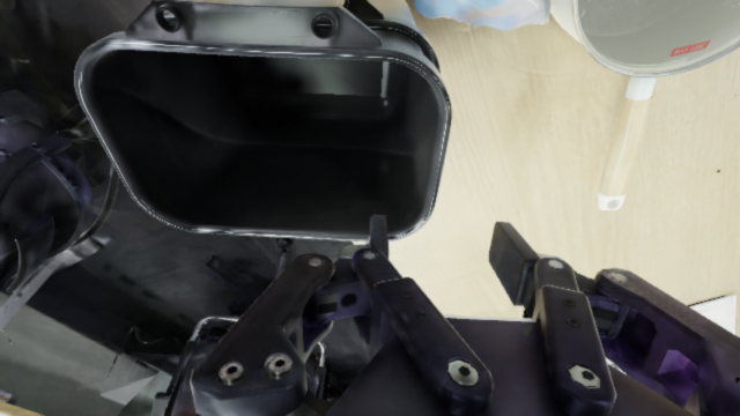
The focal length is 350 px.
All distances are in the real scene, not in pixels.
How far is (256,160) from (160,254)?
1809 mm

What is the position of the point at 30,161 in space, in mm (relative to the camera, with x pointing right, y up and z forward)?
(-735, 101, 768)

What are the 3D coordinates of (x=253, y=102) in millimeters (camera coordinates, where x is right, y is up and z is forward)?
(-114, 104, 349)

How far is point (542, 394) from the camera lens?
7.6 cm

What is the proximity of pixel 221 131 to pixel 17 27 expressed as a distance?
1296 millimetres

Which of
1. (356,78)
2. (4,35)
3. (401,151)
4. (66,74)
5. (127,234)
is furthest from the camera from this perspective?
(127,234)

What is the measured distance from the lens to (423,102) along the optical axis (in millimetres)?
236

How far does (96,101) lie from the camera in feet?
0.612

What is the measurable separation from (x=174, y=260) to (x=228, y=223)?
184.7 cm

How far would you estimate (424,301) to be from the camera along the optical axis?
3.69 inches

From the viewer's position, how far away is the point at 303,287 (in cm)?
10.5

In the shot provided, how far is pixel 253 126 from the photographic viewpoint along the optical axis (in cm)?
33.7

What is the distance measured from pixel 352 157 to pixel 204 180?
0.391 ft

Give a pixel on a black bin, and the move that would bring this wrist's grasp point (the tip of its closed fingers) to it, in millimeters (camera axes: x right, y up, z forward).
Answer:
(250,110), offset (-150, 108, 175)

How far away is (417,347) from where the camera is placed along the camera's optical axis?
8.0cm

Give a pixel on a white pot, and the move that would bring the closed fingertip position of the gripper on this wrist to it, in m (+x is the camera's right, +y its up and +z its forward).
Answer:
(630, 145), offset (0.215, 0.072, 0.164)

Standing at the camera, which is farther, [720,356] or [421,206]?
[421,206]

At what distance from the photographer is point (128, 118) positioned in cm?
21.1

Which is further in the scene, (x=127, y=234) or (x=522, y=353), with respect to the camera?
(x=127, y=234)

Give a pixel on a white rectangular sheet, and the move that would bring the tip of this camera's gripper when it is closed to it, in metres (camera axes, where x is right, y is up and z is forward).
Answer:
(730, 320), offset (0.642, -0.199, 0.491)
